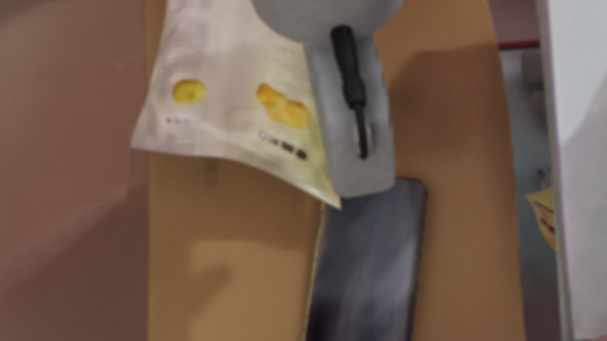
### What is the distance between the camera and the spot at (455, 236)?
Roughly 674 mm

### Measure how far the spot at (478, 286) and the spot at (219, 120) are from each other.
Roughly 229 mm

### depth of the spot at (522, 335)
Roughly 644 mm

### From the camera, how far is the spot at (478, 286)?
Roughly 660 mm

### Estimate how far from the lens the spot at (366, 71) is.
Roughly 459 mm

### Checking: how far is the spot at (542, 215) from my camera right now?
Roughly 733 mm

